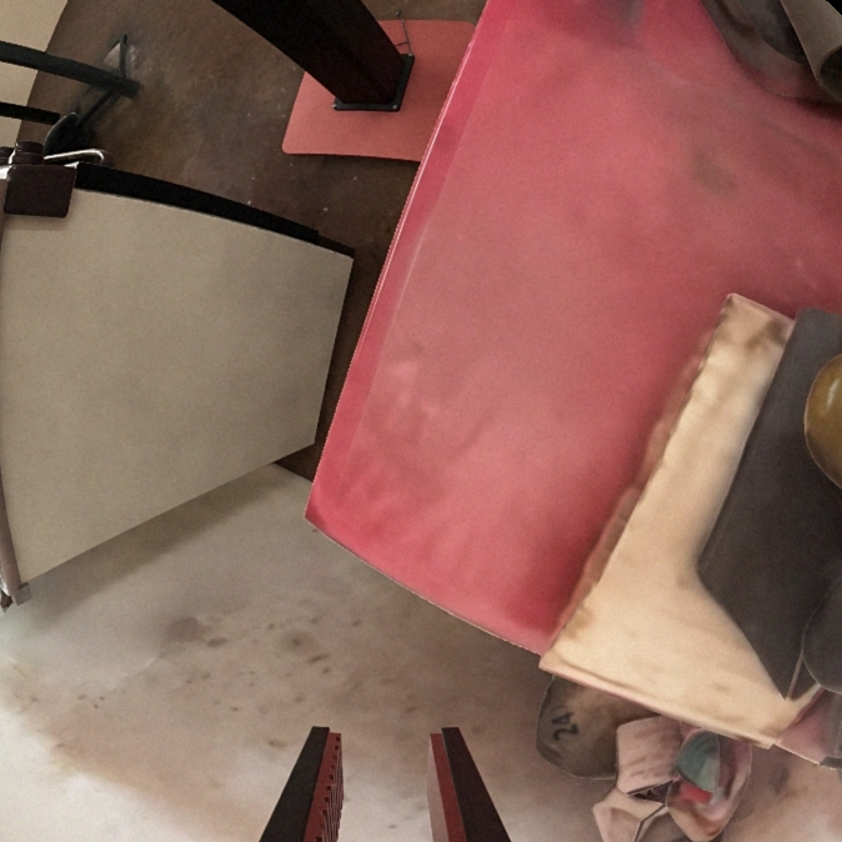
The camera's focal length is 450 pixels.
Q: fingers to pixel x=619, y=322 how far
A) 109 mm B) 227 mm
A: B) 227 mm
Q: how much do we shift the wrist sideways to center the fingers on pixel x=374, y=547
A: Left by 8 mm
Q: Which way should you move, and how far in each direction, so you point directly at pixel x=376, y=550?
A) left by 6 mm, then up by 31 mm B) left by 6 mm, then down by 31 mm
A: A) left by 6 mm, then up by 31 mm
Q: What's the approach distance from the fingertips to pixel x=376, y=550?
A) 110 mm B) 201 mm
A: B) 201 mm
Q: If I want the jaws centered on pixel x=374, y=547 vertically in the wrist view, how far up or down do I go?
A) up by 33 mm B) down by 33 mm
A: A) up by 33 mm
